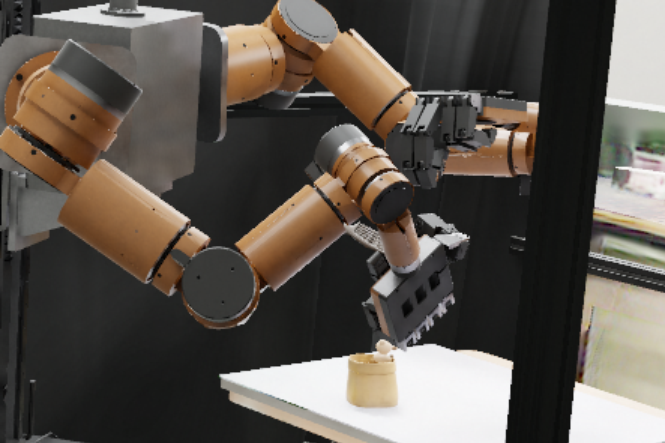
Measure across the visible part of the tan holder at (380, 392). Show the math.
True size ~ 7.7 cm
Opposite edges: (347, 373), (395, 373)
Size in pixels = 395 - 347 = 48 px
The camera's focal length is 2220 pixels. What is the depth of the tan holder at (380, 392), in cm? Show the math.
Depth = focal length * true size / size in pixels = 2220 * 7.7 / 48 = 356.1 cm
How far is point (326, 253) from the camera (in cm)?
507.6
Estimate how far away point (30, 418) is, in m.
3.80
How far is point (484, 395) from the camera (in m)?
3.67
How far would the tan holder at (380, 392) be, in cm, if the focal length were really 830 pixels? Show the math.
Depth = focal length * true size / size in pixels = 830 * 7.7 / 48 = 133.1 cm
